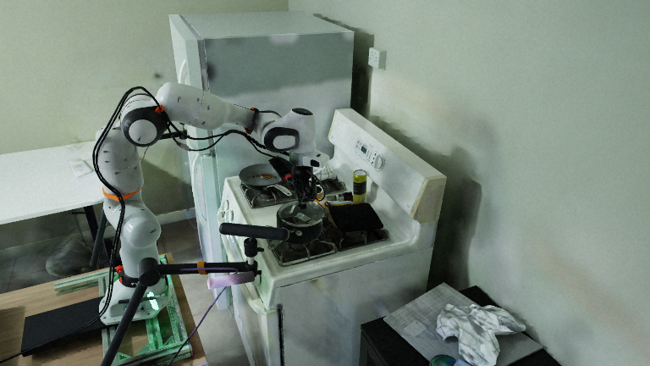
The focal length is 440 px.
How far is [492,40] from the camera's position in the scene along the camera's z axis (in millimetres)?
1403

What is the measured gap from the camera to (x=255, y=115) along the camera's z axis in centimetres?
140.4

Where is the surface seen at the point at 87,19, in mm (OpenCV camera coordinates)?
(-1364, -941, 2520)

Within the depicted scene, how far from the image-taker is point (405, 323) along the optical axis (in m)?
1.50

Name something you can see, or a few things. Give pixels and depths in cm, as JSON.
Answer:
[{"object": "checked towel", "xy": [469, 334], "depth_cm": 139.8}, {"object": "large rectangular appliance", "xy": [180, 29], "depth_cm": 192.6}, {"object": "clear pot lid", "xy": [301, 220], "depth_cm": 150.1}, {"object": "frying pan", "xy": [255, 170], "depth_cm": 199.2}, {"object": "black pot holder", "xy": [353, 221], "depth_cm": 165.2}, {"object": "grey placemat", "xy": [411, 318], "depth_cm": 151.4}]

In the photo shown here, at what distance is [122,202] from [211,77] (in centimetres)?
76.4

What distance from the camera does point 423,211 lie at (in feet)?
5.07

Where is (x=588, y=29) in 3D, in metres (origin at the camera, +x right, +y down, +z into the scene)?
(0.666, -0.388, 1.108)

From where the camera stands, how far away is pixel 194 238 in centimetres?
314.9

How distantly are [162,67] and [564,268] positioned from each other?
2.52 meters

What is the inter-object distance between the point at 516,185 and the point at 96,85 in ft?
8.09

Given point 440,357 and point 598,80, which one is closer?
point 598,80

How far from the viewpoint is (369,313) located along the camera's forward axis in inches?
66.47

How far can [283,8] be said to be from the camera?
299.4 centimetres

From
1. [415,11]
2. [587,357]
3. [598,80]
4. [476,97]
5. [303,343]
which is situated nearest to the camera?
[598,80]

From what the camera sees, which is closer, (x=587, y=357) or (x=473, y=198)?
(x=587, y=357)

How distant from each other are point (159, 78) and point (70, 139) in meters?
0.67

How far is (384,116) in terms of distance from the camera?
2.10 meters
